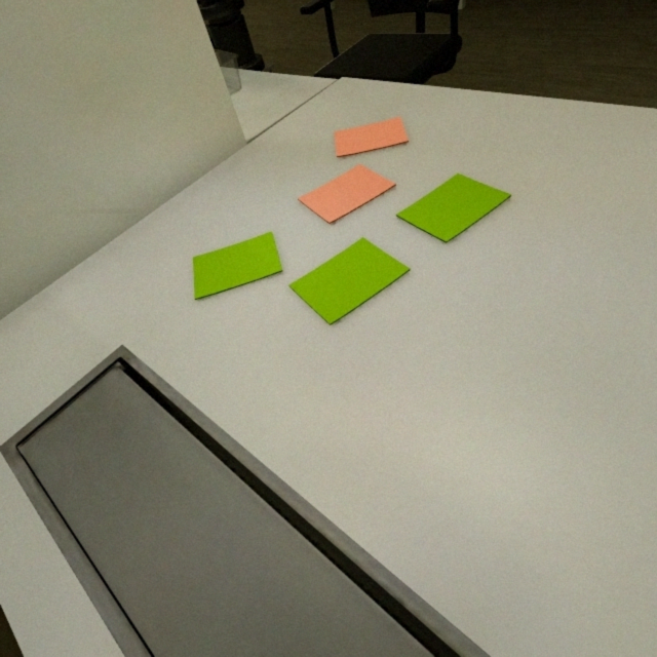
Comparing how far the spot at column 340, row 406 and the spot at column 364, row 64 are from the camera, the nearer is the spot at column 340, row 406.
Of the spot at column 641, row 382 and the spot at column 74, row 269, the more distant from the viewpoint is the spot at column 74, row 269.
Of the spot at column 413, row 349 and the spot at column 595, row 420, the lower depth value goes to the spot at column 595, row 420.
Relative to the camera, the spot at column 154, row 182 sits at a depth of 23.8 inches.
distance from the spot at column 340, row 406 to the spot at column 595, row 420 is roughly 7.3 inches
